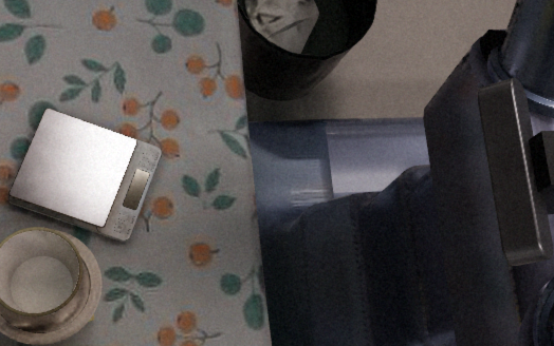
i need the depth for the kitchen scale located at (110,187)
Estimated at 86.6 cm.
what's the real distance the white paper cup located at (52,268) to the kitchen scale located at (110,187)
Approximately 12.1 cm.
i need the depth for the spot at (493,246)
Depth: 66.4 cm.
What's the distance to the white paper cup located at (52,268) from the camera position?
About 77.4 cm.
